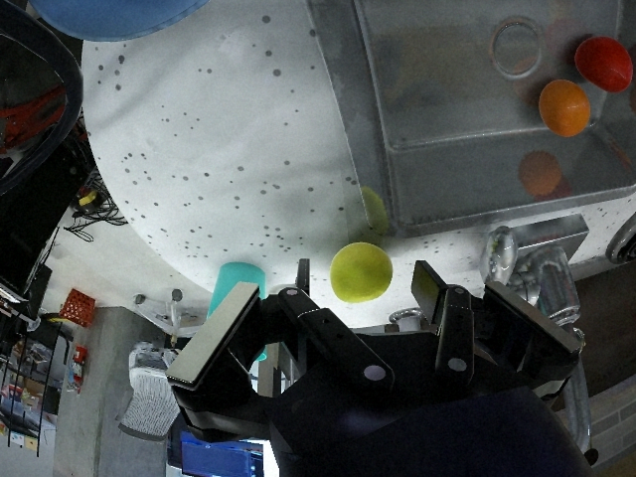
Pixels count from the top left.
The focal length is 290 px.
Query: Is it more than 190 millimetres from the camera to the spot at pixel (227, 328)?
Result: no
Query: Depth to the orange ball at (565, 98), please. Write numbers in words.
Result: one hundred twenty-three millimetres
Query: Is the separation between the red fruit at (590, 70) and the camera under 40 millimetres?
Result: no
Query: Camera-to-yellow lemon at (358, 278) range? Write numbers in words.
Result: one hundred fifty-seven millimetres
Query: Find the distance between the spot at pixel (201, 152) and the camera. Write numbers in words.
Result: one hundred twenty-eight millimetres
